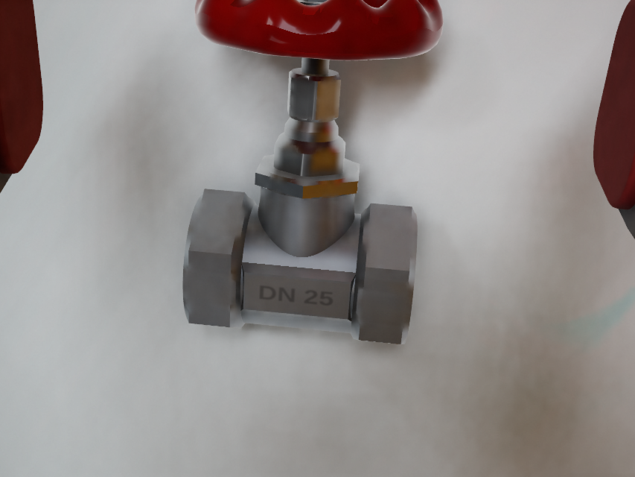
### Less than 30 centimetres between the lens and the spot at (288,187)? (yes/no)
yes

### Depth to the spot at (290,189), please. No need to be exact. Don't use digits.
twenty centimetres

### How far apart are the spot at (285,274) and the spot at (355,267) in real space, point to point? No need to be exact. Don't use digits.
two centimetres

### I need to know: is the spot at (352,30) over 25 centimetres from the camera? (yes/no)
no

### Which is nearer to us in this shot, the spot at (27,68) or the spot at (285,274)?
the spot at (27,68)

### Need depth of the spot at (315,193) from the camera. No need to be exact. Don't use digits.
twenty centimetres

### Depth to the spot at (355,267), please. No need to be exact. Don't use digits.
twenty-one centimetres

